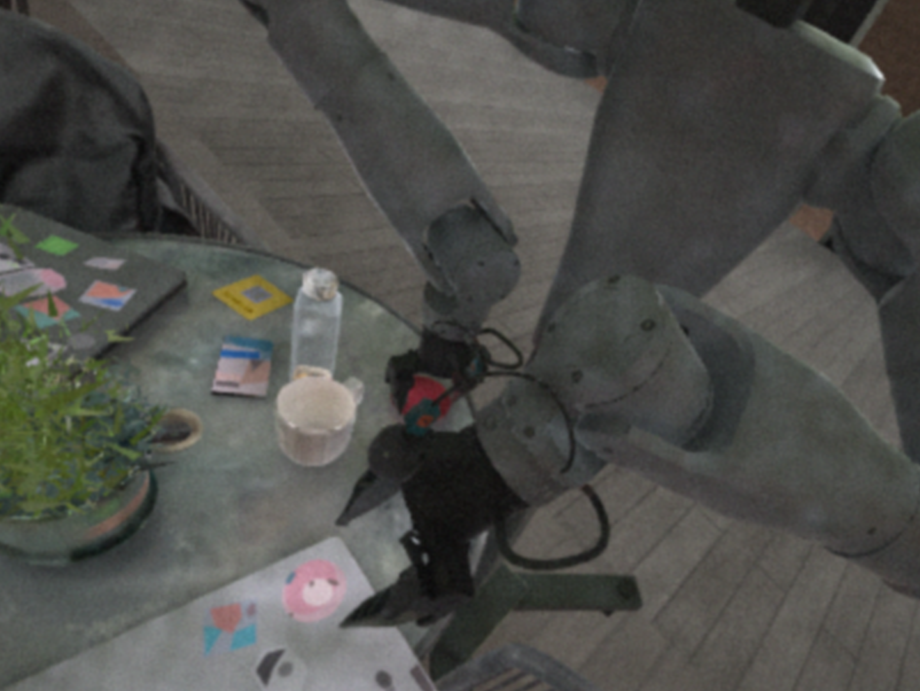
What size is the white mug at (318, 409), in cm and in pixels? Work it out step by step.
Actual size ≈ 10.8 cm
Edges: (318, 377), (318, 465)
Apparent size = 465 - 377 = 88 px
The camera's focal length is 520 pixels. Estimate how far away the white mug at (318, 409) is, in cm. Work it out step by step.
Depth = focal length × actual size / apparent size = 520 × 10.8 / 88 = 63.8 cm
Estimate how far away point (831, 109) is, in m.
0.42
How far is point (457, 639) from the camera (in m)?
1.14
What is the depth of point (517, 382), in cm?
31.8
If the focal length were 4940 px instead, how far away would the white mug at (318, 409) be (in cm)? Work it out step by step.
Depth = focal length × actual size / apparent size = 4940 × 10.8 / 88 = 606.3 cm
